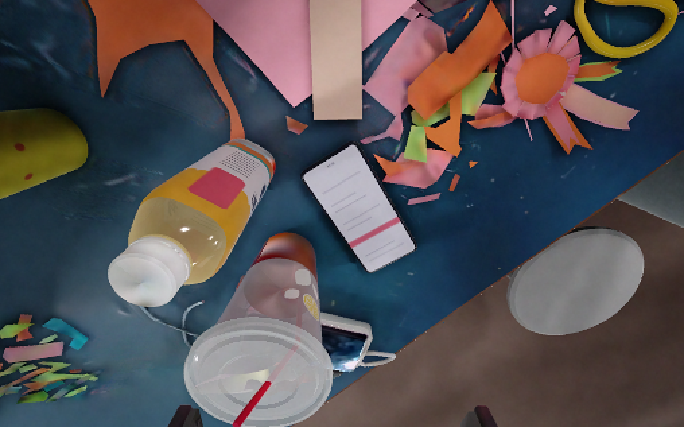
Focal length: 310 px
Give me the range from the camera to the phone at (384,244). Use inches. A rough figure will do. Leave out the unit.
15
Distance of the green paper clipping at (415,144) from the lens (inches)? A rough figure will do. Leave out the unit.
13
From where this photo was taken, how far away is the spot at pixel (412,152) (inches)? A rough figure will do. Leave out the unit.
14
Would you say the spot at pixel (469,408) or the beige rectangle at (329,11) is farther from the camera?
spot at pixel (469,408)
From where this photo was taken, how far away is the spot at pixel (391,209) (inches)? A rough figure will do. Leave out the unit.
14
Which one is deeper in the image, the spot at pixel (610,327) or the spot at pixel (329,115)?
spot at pixel (610,327)
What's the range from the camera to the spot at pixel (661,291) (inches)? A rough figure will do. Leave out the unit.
54
